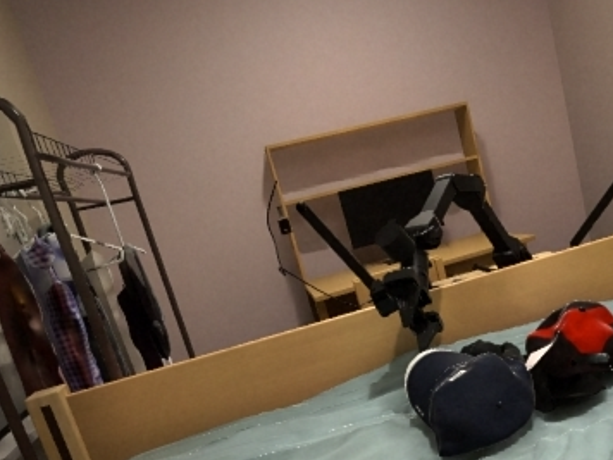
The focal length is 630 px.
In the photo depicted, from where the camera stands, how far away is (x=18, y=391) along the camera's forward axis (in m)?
2.350

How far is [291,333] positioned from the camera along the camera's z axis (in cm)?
139.0

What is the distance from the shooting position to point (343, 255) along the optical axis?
177.1cm

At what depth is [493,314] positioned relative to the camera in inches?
55.80

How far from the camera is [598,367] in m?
1.004

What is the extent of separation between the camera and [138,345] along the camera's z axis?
2.292 m

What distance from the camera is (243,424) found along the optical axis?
132.9 centimetres

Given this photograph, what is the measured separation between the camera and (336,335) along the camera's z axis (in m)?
1.396
